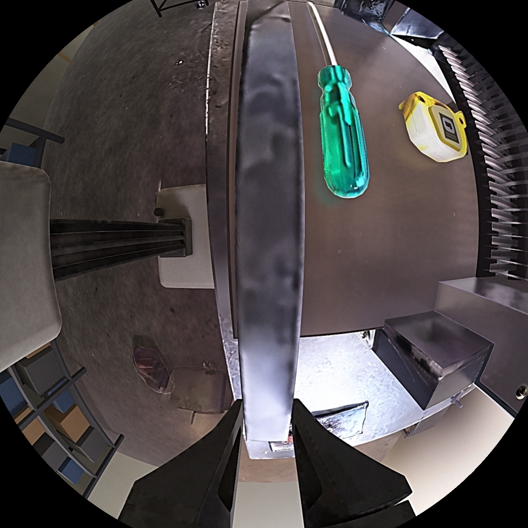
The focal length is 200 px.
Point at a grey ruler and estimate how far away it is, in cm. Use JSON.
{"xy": [264, 376], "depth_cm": 8.7}
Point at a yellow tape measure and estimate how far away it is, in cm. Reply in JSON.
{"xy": [421, 114], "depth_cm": 8.0}
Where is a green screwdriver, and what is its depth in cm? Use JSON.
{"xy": [340, 121], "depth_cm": 8.4}
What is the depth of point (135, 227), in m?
0.416
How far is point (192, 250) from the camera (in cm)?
83.7
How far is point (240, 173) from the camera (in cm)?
7.3
